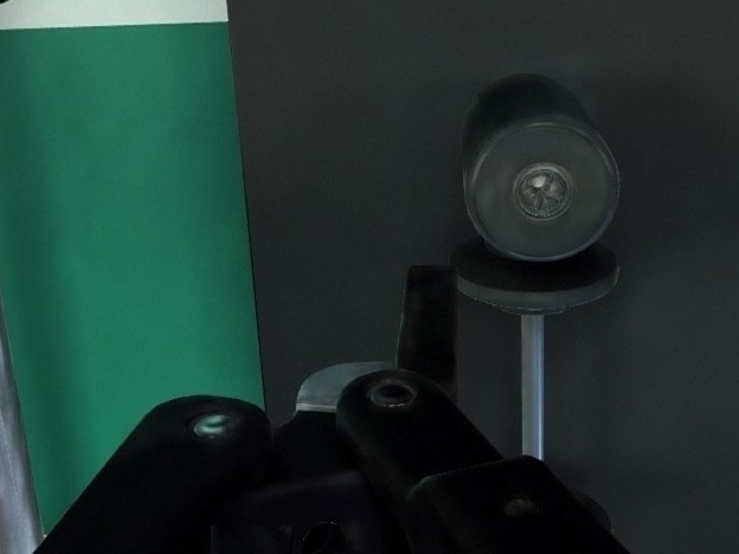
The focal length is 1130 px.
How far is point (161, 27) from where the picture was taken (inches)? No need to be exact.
Depth: 13 inches.
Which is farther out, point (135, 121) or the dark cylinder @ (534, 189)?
Point (135, 121), I'd say.
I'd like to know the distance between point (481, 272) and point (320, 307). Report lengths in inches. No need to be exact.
I get 2 inches.
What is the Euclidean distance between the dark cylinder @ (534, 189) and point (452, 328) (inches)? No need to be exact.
The distance is about 2 inches.
